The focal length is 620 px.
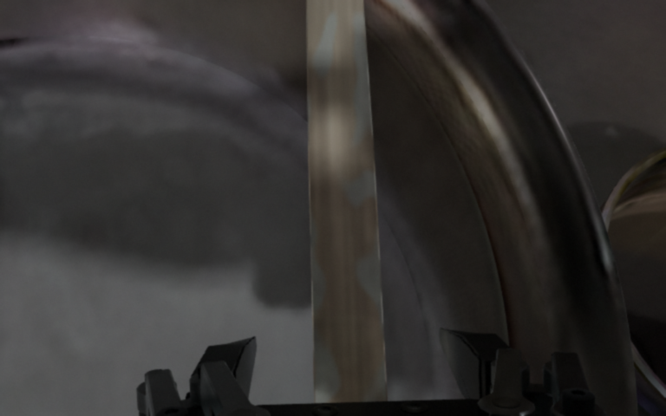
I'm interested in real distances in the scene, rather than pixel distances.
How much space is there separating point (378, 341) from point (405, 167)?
0.11 meters

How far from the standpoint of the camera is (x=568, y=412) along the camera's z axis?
0.382 feet

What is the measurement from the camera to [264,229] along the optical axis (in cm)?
34.0

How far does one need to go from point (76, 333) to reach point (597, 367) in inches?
9.64

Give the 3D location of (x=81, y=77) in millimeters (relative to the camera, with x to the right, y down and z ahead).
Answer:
(-155, -80, 379)

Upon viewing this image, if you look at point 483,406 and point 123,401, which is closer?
point 483,406

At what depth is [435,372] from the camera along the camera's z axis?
293 mm

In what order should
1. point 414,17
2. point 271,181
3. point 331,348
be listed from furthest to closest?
point 271,181, point 414,17, point 331,348

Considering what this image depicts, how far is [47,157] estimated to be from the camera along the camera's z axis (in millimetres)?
357

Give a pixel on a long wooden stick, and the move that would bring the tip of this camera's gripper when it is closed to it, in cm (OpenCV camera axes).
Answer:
(346, 73), offset (0.0, -10.3, 1.5)

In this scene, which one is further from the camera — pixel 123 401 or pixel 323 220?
pixel 123 401

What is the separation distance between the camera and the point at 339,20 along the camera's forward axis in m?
0.25

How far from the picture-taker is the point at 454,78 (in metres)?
0.26

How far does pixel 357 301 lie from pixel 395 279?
0.10 metres

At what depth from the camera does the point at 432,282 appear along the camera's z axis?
0.30m

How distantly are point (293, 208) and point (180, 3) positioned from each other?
13.1 centimetres

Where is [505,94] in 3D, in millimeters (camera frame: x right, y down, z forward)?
(69, -45, 248)

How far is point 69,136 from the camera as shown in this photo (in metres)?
0.36
